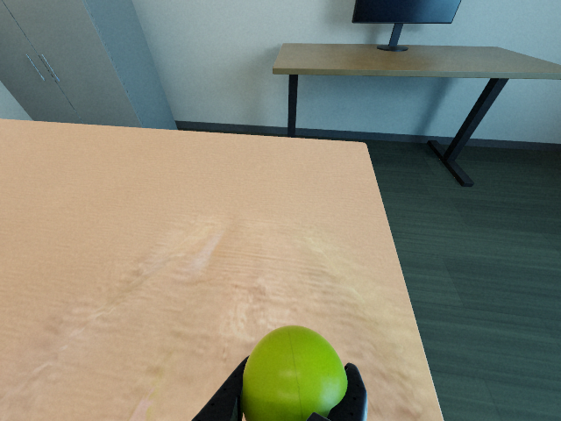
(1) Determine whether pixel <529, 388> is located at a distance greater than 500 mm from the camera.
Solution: Yes
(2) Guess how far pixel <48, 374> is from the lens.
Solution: 213 mm
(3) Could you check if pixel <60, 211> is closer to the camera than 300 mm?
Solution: No
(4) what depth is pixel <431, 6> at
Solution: 1263 mm
